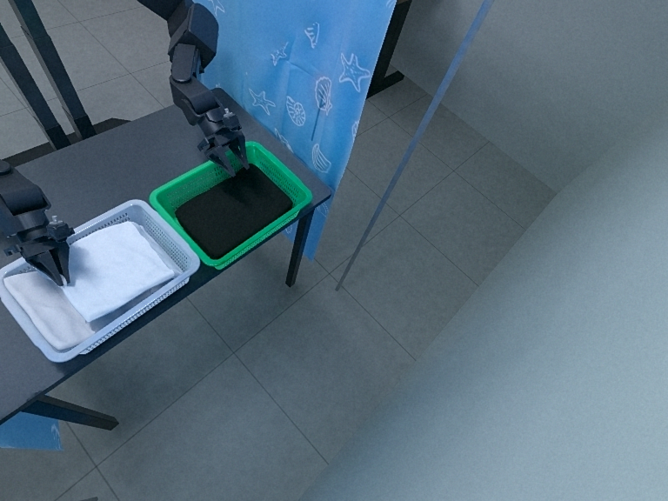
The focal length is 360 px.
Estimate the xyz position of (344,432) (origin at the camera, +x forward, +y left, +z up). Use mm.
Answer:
(1525, -45, -762)

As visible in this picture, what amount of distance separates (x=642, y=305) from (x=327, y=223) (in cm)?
160.5

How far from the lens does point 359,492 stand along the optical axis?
86.4cm

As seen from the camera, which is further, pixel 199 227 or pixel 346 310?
pixel 346 310

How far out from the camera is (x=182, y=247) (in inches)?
34.32

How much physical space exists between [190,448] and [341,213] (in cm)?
132.5

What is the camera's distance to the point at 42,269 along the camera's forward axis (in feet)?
2.356

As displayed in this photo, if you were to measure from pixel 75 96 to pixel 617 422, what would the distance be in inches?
63.39

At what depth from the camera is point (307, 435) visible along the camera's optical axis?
1492mm

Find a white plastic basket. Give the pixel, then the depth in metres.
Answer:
(139, 217), 0.936 metres

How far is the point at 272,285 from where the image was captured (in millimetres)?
1781

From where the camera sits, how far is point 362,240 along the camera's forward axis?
1.415 meters

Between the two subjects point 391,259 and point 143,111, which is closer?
point 391,259

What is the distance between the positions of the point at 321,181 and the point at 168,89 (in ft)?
5.469

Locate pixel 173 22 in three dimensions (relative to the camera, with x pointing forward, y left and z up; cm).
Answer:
(98.0, 43.1, 61.3)

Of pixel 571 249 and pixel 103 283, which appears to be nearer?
pixel 103 283

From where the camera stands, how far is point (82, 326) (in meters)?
0.777

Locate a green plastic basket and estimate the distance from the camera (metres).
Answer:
[254,156], 1.099 metres

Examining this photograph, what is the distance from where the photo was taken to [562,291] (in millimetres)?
832
